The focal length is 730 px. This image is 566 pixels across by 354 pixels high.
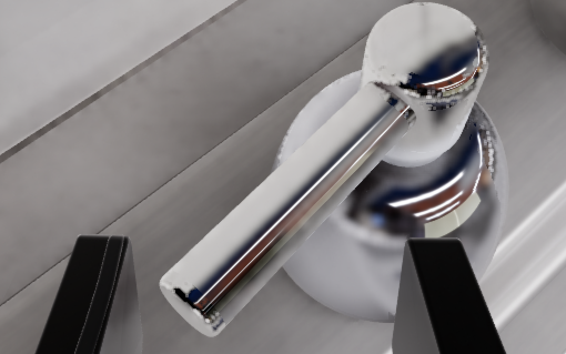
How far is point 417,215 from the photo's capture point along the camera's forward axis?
5.58 inches

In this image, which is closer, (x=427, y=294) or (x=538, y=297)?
(x=427, y=294)

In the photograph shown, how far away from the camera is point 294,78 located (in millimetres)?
208

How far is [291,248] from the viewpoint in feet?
0.37

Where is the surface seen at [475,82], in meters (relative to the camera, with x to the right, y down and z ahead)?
(0.032, -0.016, 0.123)

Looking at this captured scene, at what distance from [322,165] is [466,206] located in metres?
0.04

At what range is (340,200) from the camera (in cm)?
11.9

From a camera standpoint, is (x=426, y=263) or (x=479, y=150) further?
(x=479, y=150)

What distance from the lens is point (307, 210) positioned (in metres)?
0.11

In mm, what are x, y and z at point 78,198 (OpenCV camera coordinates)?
(-53, 5, 187)

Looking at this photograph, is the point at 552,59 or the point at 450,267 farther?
the point at 552,59

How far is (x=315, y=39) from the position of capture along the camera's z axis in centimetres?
21.5

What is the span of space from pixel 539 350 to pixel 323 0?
0.12 metres

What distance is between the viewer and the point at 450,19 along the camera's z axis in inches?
4.95

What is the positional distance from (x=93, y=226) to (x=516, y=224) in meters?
0.10

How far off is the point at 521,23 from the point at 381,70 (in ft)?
0.35

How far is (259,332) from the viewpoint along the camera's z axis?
6.51 inches
